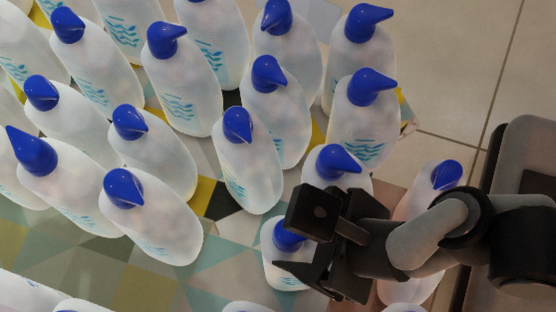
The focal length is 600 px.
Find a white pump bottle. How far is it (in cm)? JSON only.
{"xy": [167, 55], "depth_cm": 73.2}
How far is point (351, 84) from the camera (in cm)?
67.3
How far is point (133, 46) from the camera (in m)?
0.91
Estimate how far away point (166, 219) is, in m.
0.63
